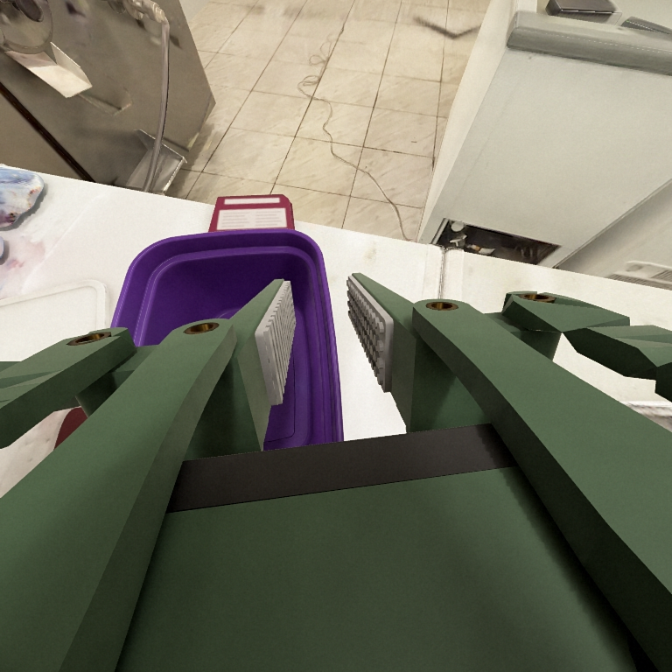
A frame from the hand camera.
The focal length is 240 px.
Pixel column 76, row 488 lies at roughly 1.7cm from the camera.
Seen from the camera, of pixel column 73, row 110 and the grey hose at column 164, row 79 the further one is the grey hose at column 164, row 79.
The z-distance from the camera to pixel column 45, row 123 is 88.0cm.
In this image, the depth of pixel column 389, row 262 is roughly 32.2cm.
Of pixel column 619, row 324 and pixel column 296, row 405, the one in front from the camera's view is pixel column 619, row 324.
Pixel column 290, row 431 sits 18.2cm from the camera.
